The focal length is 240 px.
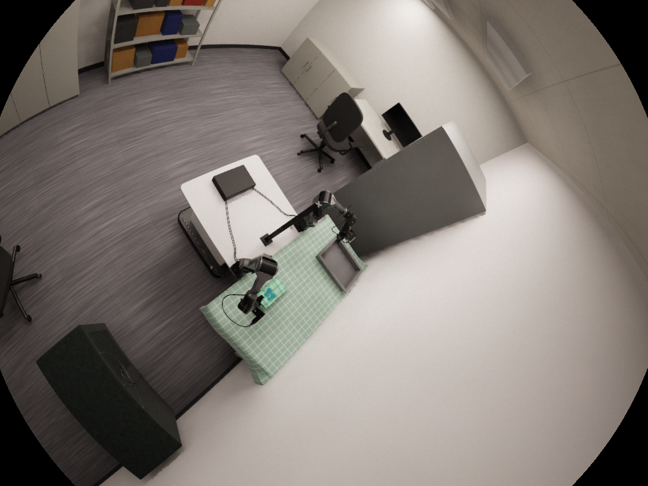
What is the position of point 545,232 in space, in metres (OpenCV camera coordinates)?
(1.156, -0.055, 0.868)

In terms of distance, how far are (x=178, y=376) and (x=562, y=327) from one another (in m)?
2.376

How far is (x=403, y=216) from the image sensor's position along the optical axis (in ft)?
6.590

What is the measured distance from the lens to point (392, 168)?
184.3 cm

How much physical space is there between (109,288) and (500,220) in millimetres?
2960

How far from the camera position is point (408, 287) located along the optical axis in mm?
1403

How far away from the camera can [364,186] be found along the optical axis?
209.4 centimetres

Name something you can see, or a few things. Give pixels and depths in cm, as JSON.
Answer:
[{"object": "black box", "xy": [237, 182], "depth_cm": 150.6}, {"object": "tub", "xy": [339, 260], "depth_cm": 194.5}]

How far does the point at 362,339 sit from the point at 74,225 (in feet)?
7.885

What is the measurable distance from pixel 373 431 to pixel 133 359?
1835 millimetres

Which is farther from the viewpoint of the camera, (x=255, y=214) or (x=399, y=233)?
(x=399, y=233)

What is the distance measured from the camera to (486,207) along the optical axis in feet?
5.306

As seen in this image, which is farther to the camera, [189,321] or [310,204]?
[310,204]

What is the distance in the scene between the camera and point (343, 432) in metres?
0.684

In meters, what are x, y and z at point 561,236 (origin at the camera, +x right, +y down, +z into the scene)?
(1.149, -0.029, 0.749)

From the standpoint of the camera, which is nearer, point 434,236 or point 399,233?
point 434,236

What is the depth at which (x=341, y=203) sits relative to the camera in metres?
2.343

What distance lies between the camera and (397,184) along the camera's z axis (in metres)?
1.890
